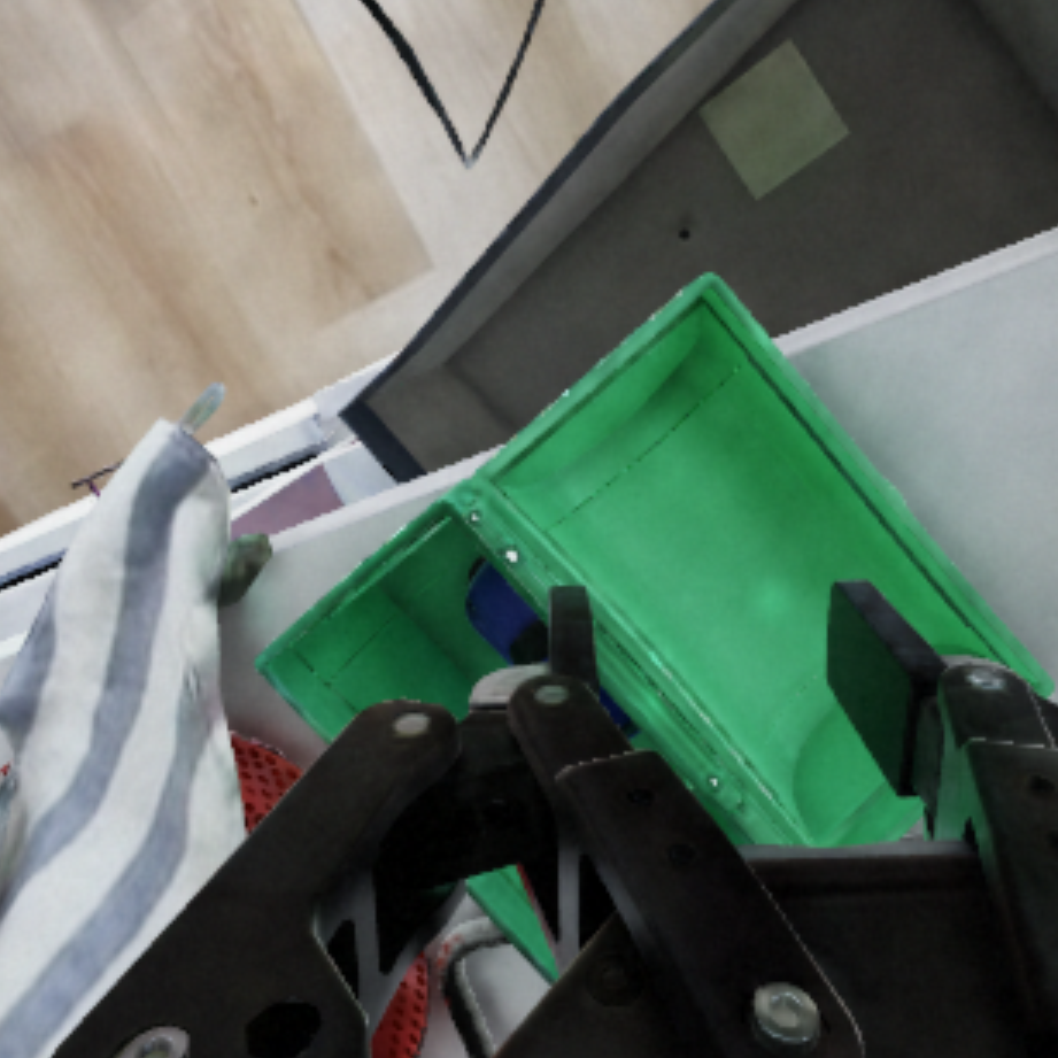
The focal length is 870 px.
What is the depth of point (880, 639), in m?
0.139
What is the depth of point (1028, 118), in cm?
37.4
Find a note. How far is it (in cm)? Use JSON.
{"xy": [759, 139], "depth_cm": 39.9}
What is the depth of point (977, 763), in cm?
9.5
